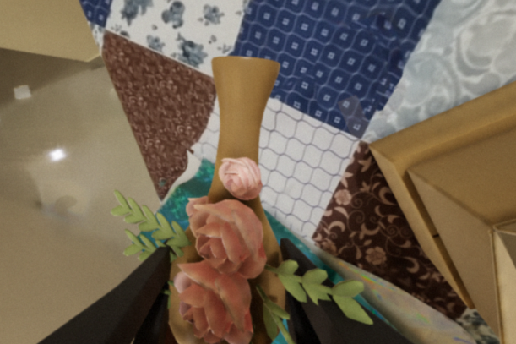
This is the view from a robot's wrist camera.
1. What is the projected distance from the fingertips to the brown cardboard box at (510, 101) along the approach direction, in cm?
13.8 centimeters
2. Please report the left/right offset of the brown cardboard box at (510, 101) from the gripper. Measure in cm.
24.6 centimeters to the right
